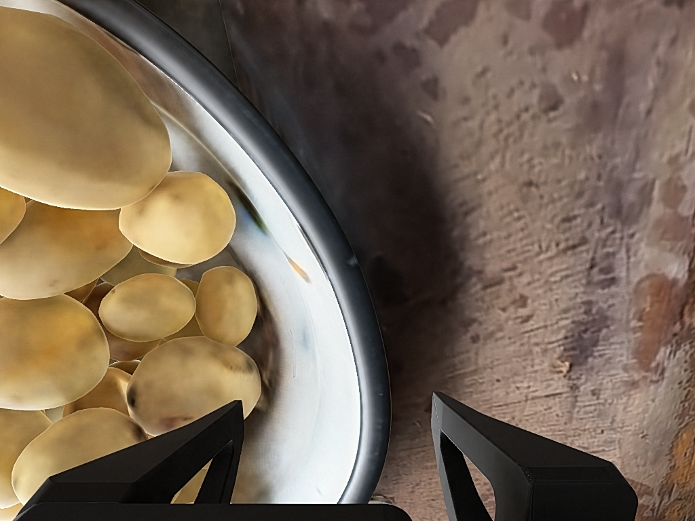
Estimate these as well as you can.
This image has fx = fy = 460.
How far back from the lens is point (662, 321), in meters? Its depth is about 0.250 m.
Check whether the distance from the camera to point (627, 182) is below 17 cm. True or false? False.
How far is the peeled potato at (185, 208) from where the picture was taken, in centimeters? That's 21.9 cm.
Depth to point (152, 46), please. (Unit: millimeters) 187 mm.
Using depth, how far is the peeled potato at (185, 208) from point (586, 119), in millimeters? approx 191 mm
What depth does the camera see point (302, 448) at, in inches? It's 12.9 in away.
